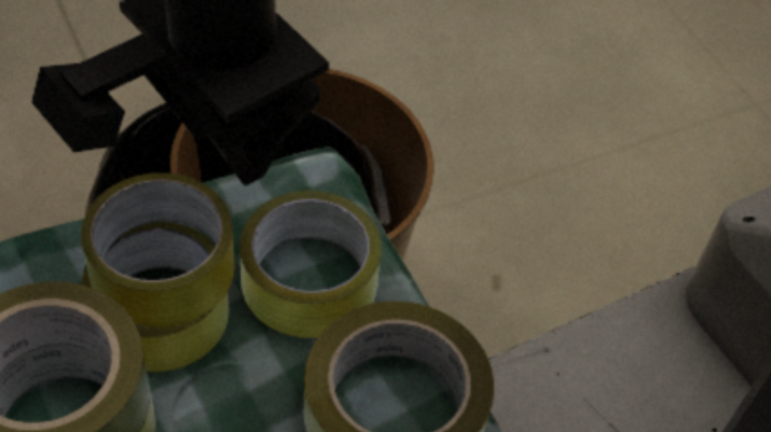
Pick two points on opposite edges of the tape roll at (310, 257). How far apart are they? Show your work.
Physical size: about 10.1 cm
Edges: (310, 190), (310, 338)
Apparent size = 338 - 190 = 148 px
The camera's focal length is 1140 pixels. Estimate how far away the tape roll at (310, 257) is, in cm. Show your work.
Distance = focal length * physical size / apparent size = 1140 * 10.1 / 148 = 77.8 cm
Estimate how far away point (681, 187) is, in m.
1.428
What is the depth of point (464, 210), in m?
1.387
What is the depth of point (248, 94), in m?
0.581
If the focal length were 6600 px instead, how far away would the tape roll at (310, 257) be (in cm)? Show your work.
Distance = focal length * physical size / apparent size = 6600 * 10.1 / 148 = 450.4 cm
